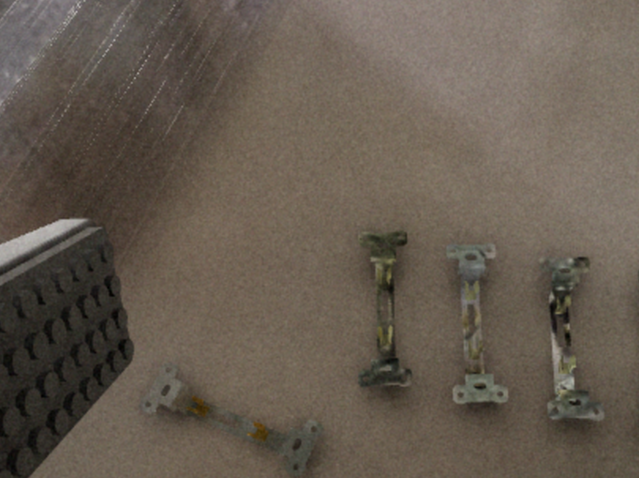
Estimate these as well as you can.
Question: Is the grey metal bracket near column 253, row 428 located at the right of the gripper, in this picture?
(A) No (B) Yes
Answer: A

Question: How far does the arm still need to advance before the fingertips are even with the surface at column 335, row 362?
(A) 0.238 m (B) 0.861 m (C) 0.125 m (D) 0.452 m
Answer: A

Question: What is the Euclidean distance from the gripper fingertips to the surface at column 584, row 459?
(A) 0.282 m (B) 0.582 m
Answer: A

Question: What's the planar correction from the current tool axis to the surface at column 335, row 362?
(A) 0.041 m right / 0.141 m down (B) 0.041 m left / 0.141 m down (C) 0.041 m left / 0.141 m up (D) 0.041 m right / 0.141 m up
Answer: B

Question: How far forward along the approach axis does the grey metal bracket near column 253, row 428 sit relative to the gripper's fingertips?
(A) 0.129 m (B) 0.206 m
Answer: B

